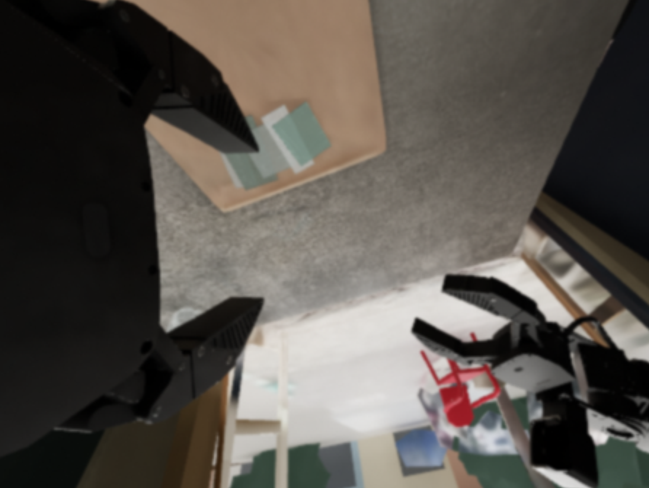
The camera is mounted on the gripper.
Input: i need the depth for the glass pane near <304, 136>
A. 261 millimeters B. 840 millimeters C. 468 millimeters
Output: A
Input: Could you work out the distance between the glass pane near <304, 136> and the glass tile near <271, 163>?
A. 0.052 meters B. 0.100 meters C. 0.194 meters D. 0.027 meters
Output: A
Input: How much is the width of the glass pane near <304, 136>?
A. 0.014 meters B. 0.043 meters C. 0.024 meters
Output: B
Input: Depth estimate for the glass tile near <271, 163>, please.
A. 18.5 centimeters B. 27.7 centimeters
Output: B
